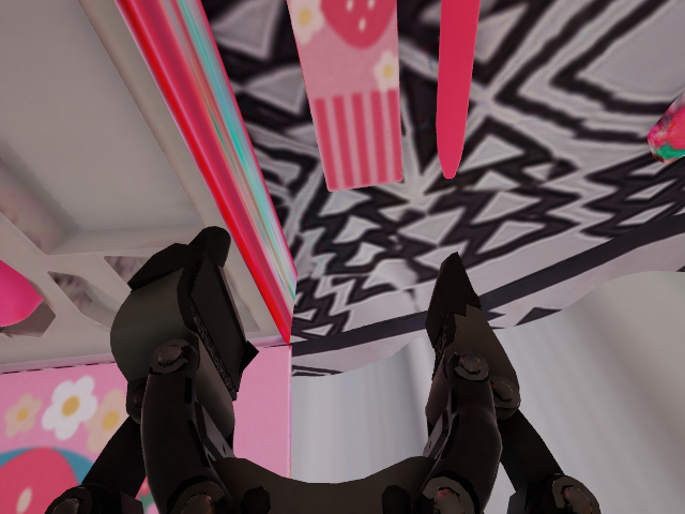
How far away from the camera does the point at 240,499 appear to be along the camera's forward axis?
60 millimetres

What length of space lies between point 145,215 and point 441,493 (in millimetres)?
170

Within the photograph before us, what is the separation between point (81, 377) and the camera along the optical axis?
21.0 cm

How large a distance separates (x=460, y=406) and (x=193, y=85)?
13.5cm

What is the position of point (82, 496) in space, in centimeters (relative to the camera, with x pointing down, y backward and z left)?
(4.8, -6.5, 5.3)

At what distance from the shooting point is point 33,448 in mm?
194

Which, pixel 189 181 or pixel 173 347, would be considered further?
pixel 189 181

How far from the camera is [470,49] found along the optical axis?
0.450ft

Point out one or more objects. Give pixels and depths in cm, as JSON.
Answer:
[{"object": "pink pencil case", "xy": [360, 137], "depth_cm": 15.9}, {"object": "pink stick", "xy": [447, 132], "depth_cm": 16.1}]

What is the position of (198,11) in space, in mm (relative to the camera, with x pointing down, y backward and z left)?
(-100, -132, 59)

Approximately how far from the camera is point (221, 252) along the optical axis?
0.099 meters

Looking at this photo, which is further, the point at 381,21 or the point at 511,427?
the point at 381,21

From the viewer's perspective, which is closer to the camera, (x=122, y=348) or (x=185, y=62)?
(x=122, y=348)

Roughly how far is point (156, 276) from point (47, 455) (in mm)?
199

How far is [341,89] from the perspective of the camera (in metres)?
0.144

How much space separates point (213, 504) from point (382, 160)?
151 millimetres

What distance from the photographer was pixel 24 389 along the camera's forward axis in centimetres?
21.2

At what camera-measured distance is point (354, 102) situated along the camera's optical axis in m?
0.147
